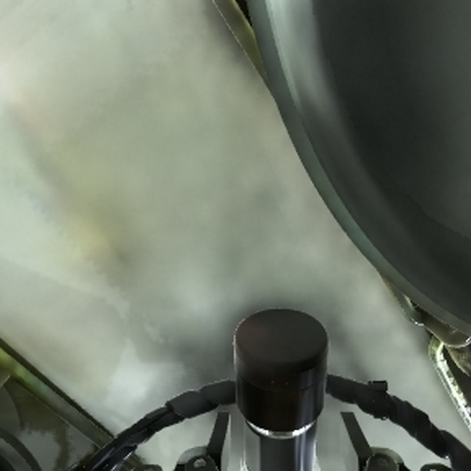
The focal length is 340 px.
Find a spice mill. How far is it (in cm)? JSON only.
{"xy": [262, 352], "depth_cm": 13.5}
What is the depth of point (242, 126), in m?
0.139
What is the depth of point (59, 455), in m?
0.218
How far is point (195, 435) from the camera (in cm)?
19.2
